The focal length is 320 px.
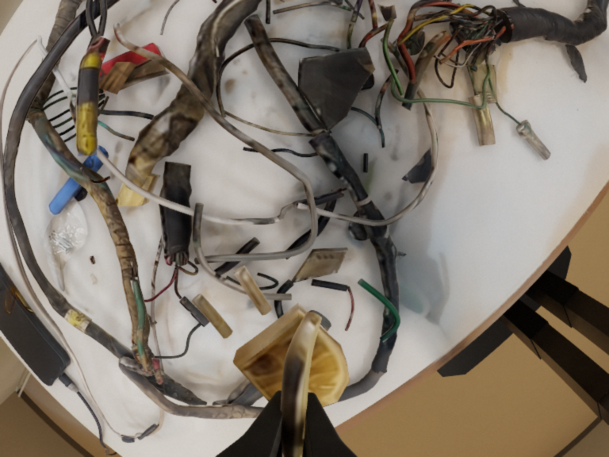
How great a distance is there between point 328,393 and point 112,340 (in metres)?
0.195

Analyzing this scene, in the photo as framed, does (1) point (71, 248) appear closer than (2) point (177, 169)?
No

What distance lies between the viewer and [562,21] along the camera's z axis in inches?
5.88

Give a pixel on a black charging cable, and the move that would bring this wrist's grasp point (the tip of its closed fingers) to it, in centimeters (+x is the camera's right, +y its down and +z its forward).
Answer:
(66, 378), offset (-25.0, 9.8, 14.5)

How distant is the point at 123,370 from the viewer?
0.201 m

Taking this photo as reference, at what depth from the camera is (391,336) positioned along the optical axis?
8.51 inches

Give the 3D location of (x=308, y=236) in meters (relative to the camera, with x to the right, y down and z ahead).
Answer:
(0.002, 0.005, 0.206)

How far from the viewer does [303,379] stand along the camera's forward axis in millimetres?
81

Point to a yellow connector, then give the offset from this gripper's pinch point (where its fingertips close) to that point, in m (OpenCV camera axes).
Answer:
(282, 353), offset (-0.004, -0.019, 0.003)

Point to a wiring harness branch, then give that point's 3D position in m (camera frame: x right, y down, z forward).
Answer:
(142, 333), at (-0.110, 0.072, 0.189)

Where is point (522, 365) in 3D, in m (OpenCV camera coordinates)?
(1.058, 0.662, 1.182)

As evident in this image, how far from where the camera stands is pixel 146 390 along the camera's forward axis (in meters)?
0.202

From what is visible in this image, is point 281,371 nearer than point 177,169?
Yes

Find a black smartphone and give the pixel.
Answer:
(44,351)

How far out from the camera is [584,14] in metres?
0.152

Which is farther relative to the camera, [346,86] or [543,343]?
[543,343]

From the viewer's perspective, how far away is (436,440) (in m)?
1.284

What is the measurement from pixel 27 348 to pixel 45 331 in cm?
5.3

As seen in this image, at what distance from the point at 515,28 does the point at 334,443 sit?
0.255m

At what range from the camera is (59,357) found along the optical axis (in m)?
0.232

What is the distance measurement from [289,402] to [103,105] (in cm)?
21.6
